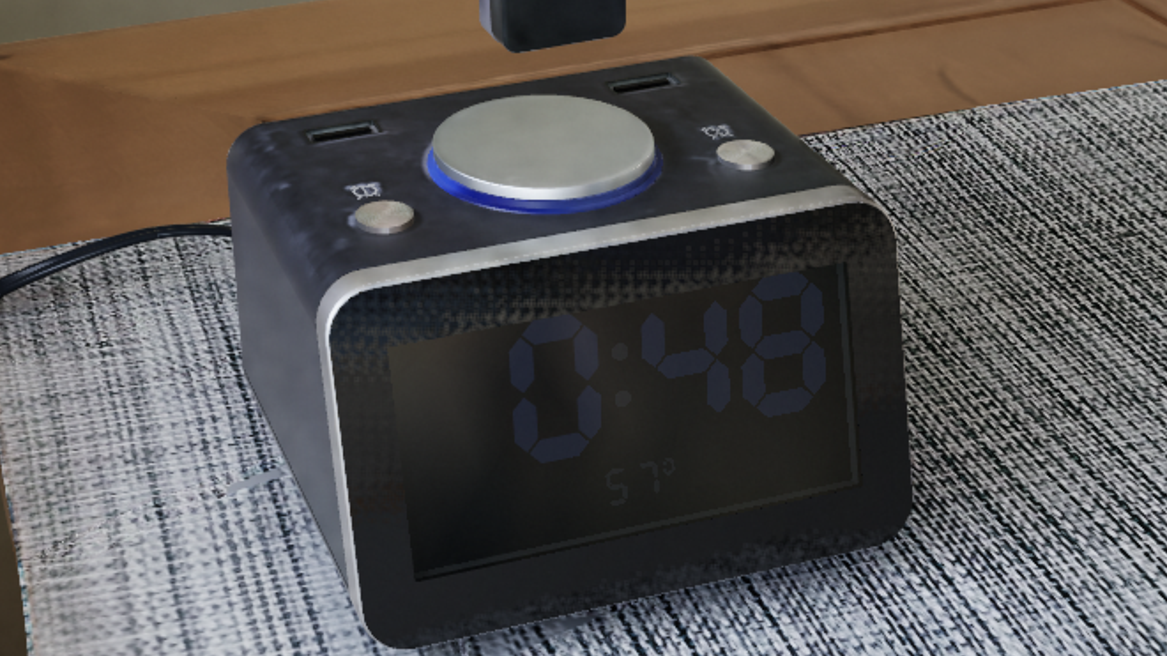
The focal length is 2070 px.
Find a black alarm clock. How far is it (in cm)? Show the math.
Location: (649, 365)
Edge pixels: (254, 399), (899, 296)
Size in the image = √((899 − 254)² + (399 − 296)²) = 653 px
True size ≈ 11.4 cm
Depth = focal length × true size ÷ size in the image = 2070 × 11.4 ÷ 653 = 36.1 cm
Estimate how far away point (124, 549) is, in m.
0.37
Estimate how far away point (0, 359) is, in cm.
43.5
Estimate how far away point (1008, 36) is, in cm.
57.8
